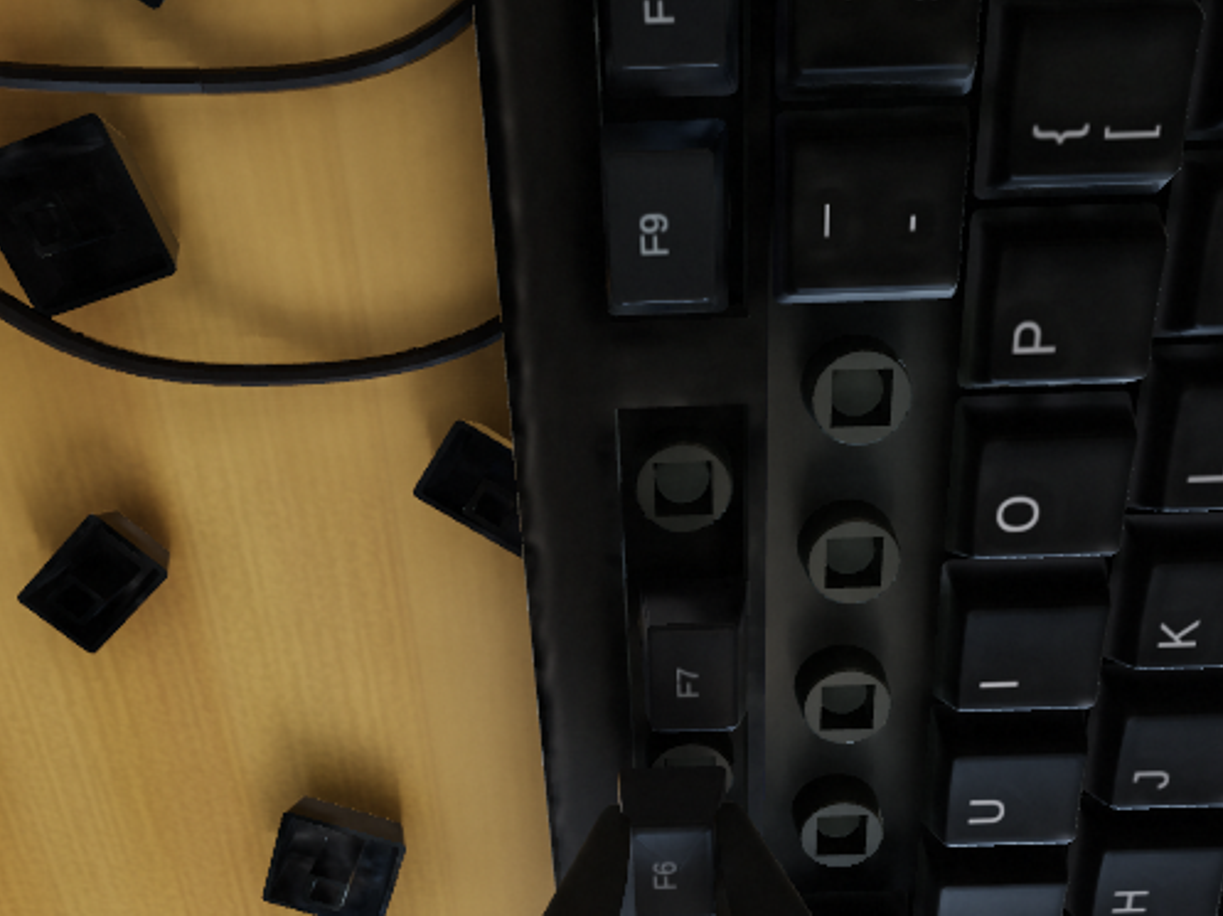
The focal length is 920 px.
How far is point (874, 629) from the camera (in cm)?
10.9
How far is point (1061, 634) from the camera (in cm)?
9.8
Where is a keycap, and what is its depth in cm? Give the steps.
Position in the image: (316, 838)
Edge pixels: (275, 845), (396, 878)
Apparent span = √((396 − 275)² + (878 − 845)²) = 125 px
Physical span ≈ 1.8 cm
Distance from the camera = focal length × physical span / apparent span = 920 × 1.8 / 125 = 13.2 cm
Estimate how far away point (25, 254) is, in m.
0.10
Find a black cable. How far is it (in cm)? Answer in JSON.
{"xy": [99, 82], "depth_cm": 9.6}
